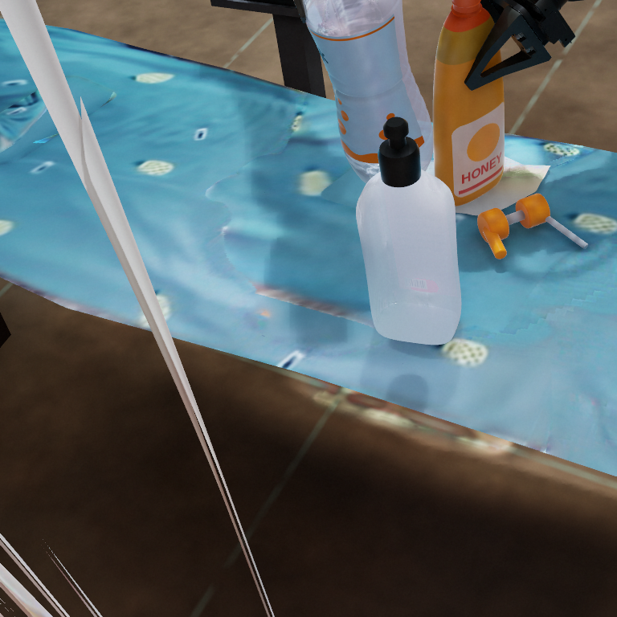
What's the z-distance of the orange bottle located at (474, 136) from the camera?

1.030m

Length of the straight line joining the point at (390, 153) and the orange bottle located at (474, 136)?

0.218m

what depth is the point at (390, 153) at

0.840m

What is the depth value of the point at (488, 173)?

1.075m

Find the distance between the point at (353, 129) and the camera.

1.004m

Camera-to-point at (474, 20) range?

0.954m

Camera-to-point at (475, 128) range?

1.024m

From this vantage point, how far off is the point at (497, 98)?

1.023m

